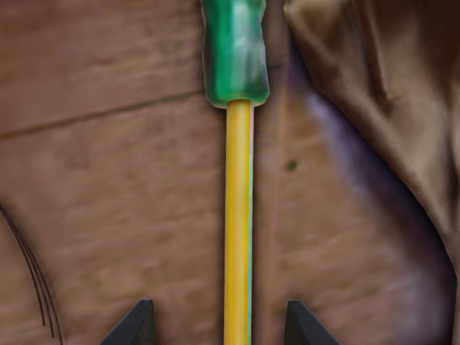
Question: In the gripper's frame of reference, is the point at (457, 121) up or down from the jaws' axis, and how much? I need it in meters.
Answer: The TCP, moving up or down in the gripper's frame to center on the point at (457, 121), needs to go 0.044 metres up.

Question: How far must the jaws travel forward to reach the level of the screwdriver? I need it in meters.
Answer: About 0.034 metres.

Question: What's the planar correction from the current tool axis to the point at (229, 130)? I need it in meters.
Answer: Aligning the claw with the point at (229, 130) in the tool frame takes 0.003 metres to the right and 0.041 metres up.

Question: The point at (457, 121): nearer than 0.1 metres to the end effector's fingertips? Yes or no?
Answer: Yes.

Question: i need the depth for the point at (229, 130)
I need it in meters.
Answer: Close to 0.111 metres.

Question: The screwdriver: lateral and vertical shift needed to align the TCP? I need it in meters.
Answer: Move 0.004 metres to the right and 0.063 metres up to align with the screwdriver.

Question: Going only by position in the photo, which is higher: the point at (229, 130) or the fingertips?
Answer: The point at (229, 130) is higher in the photo.

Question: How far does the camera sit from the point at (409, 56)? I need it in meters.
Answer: Roughly 0.114 metres from the viewpoint.

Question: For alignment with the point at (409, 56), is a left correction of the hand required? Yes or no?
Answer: No.

